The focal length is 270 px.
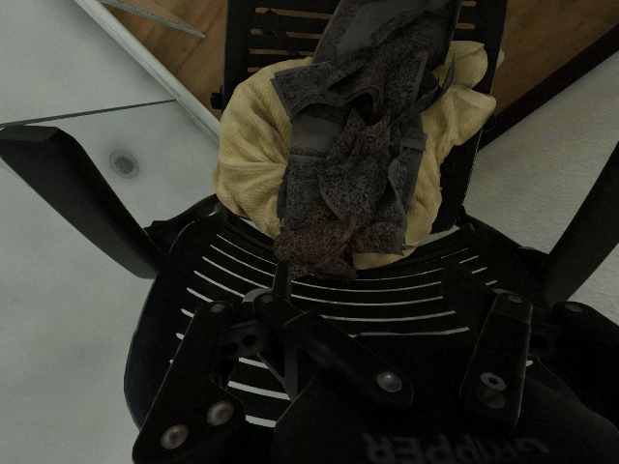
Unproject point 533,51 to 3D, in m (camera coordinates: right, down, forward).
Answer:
(0.664, -0.535, 0.810)

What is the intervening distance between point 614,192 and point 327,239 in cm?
29.0

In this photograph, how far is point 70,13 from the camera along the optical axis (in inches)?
31.56

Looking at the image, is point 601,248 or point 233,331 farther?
point 601,248

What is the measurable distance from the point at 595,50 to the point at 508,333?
113.7 centimetres

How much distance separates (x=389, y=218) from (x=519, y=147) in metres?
0.653

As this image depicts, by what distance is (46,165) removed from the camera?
20.1 centimetres

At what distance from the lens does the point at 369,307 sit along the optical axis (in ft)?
1.281

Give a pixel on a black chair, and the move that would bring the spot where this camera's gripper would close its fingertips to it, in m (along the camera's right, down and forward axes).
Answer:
(88,195), offset (-0.216, -0.050, 0.057)

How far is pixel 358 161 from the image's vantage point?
1.064ft

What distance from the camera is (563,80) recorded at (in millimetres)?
772

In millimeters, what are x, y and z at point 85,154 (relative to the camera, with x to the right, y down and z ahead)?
(-177, -61, 216)

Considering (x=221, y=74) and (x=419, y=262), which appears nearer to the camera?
(x=419, y=262)

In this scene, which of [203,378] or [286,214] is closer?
[203,378]

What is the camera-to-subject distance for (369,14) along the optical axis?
33.5cm

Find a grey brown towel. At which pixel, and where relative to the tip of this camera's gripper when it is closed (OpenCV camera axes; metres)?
(358, 130), offset (0.027, -0.144, 0.163)

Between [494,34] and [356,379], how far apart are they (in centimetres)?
52.2

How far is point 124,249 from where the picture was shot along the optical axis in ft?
0.979

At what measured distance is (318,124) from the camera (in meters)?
0.335
